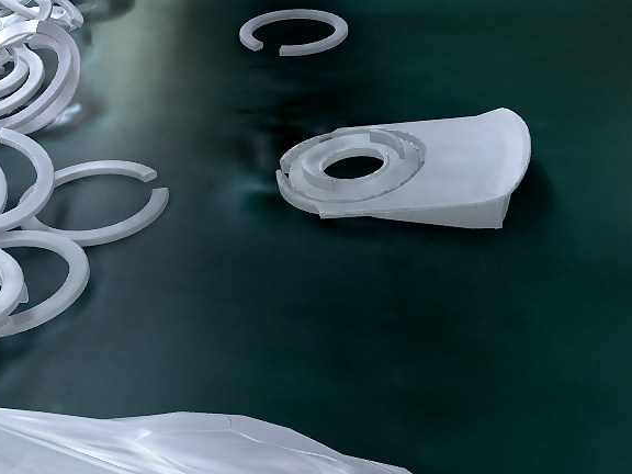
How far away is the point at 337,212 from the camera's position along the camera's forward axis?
0.289 metres

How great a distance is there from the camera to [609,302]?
0.842 feet

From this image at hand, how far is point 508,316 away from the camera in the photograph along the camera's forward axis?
253mm

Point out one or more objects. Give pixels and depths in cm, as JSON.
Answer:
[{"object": "white split ring", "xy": [327, 18], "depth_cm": 43.8}, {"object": "white housing", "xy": [456, 157], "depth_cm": 30.0}]

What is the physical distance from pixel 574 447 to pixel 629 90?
0.656 ft

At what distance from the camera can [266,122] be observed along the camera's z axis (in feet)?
1.172

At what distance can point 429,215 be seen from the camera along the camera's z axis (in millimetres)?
286

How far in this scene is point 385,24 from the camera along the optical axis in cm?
43.7

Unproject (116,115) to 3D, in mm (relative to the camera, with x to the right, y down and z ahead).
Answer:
(-82, -50, 368)

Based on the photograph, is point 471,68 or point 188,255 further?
point 471,68

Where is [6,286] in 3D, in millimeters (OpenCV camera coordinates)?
(-86, 14, 246)

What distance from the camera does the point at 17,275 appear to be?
25.1 centimetres

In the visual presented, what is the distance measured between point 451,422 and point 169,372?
0.076m

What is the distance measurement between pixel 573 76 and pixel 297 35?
131 millimetres

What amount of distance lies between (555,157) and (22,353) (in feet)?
0.640

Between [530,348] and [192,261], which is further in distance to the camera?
[192,261]

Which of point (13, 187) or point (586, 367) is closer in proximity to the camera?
point (586, 367)

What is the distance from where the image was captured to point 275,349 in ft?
0.806
